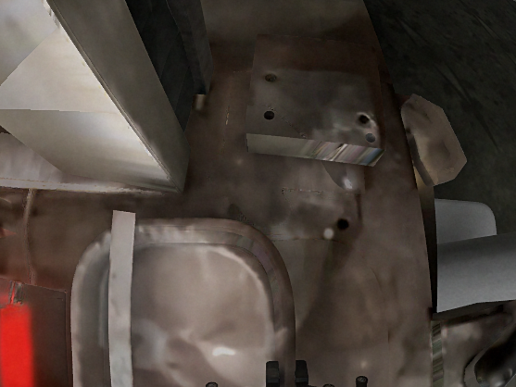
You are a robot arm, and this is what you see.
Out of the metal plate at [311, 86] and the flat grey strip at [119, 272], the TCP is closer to the flat grey strip.
